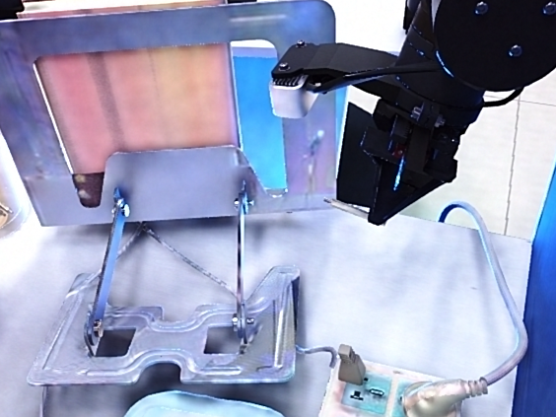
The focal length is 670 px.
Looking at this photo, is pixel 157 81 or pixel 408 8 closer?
pixel 157 81

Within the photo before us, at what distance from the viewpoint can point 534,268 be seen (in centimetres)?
55.4

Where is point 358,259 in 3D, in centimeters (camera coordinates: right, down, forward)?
(7.3, 4.6, 61.2)

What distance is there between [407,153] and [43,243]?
1.350ft

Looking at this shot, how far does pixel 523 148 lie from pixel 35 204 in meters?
1.565

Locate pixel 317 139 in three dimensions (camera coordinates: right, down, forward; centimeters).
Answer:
(3.4, -5.8, 56.9)

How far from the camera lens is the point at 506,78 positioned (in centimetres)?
31.9

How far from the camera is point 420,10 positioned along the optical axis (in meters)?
0.390

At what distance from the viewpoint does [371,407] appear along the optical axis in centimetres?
46.8

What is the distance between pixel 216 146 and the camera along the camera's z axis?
57.2 centimetres

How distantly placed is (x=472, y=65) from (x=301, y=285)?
1.035 ft

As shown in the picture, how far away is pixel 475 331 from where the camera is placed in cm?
54.9

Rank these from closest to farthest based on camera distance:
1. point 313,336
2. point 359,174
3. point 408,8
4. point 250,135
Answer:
1. point 313,336
2. point 408,8
3. point 250,135
4. point 359,174

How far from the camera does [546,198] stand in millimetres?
570

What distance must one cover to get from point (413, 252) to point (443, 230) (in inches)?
1.64

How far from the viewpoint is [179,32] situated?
19.55 inches

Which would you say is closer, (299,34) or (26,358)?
(299,34)
